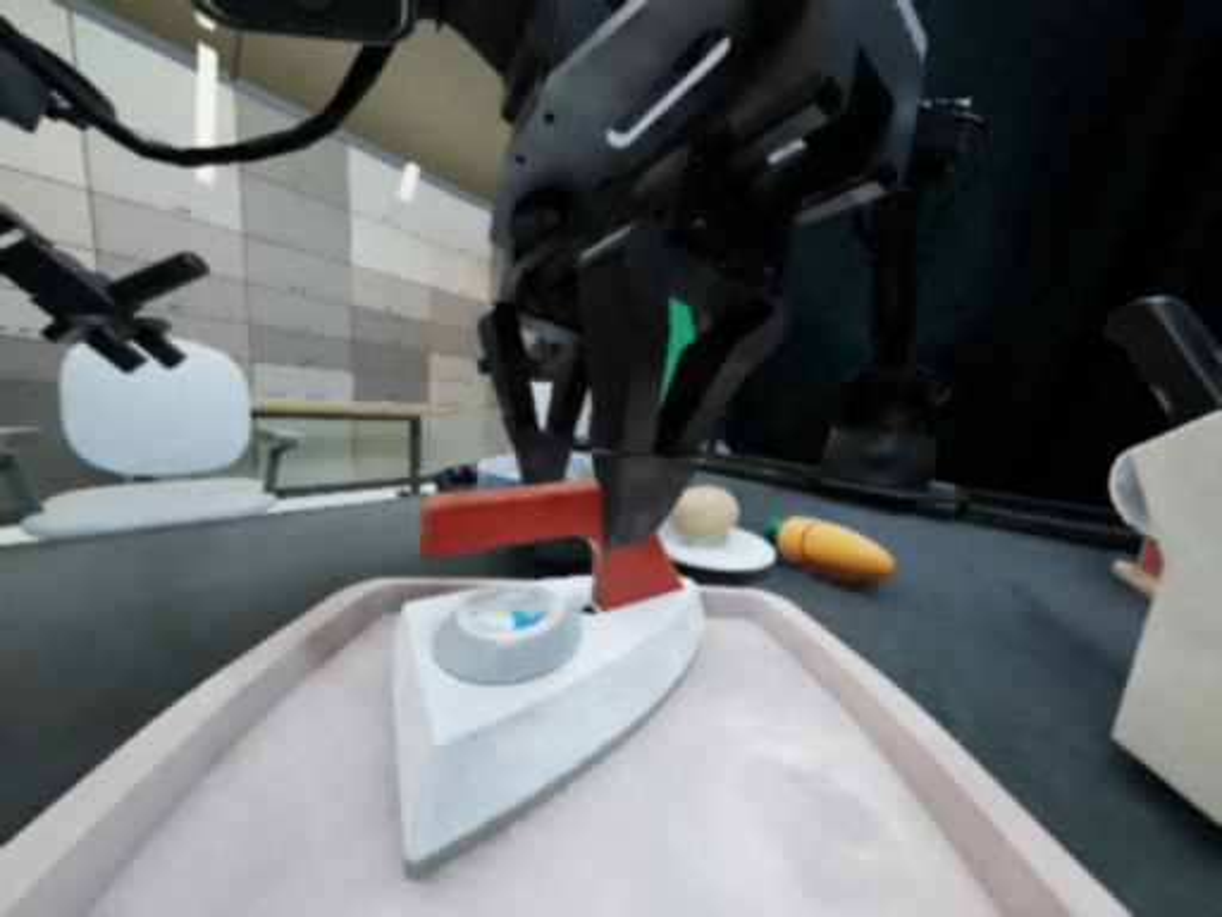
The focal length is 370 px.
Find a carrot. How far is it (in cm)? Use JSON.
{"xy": [874, 564], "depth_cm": 22.4}
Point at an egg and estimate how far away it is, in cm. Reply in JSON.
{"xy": [695, 524], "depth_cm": 27.3}
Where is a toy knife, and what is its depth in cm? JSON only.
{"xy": [1180, 380], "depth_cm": 12.2}
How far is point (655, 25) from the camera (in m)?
0.07
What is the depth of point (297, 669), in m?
0.13
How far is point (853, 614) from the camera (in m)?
0.20
